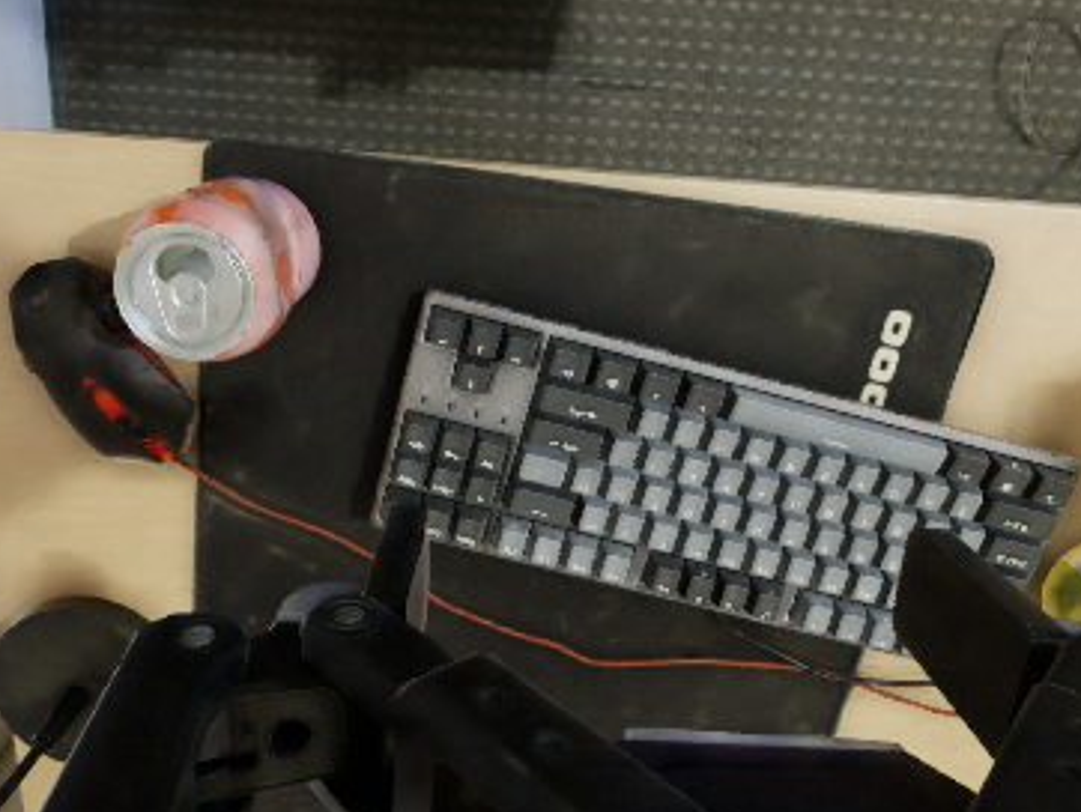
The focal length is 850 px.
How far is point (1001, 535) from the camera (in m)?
0.449
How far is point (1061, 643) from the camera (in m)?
0.118
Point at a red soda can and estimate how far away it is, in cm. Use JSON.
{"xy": [231, 246], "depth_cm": 32.0}
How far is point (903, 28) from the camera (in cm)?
109.7
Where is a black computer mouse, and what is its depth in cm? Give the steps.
Pixel: (88, 344)
Endpoints: (34, 266), (162, 465)
Apparent size = sqrt((162 - 34)^2 + (465 - 266)^2) = 237 px
Physical size ≈ 12.3 cm
Distance = focal length * physical size / apparent size = 850 * 12.3 / 237 = 44.1 cm
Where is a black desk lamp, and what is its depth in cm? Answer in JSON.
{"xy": [73, 670], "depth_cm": 51.2}
